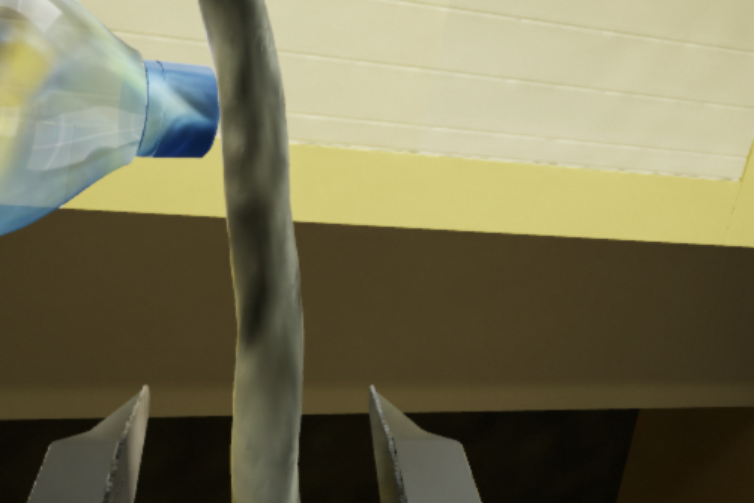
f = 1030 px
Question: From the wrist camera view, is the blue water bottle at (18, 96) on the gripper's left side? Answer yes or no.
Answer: yes

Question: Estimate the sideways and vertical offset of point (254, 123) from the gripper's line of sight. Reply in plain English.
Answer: To center point (254, 123) on the tool axis, the gripper moves 0.1 cm left and 5.2 cm up.

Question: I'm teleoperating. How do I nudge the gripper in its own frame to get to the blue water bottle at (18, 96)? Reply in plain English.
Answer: The TCP reaches the blue water bottle at (18, 96) after a tool-frame translation of 6.0 cm left, 4.7 cm up and 6.7 cm forward.

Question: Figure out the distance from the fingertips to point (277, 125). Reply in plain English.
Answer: Measured from the fingertips, point (277, 125) is 5.4 cm away.

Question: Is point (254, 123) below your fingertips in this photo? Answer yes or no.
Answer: No.

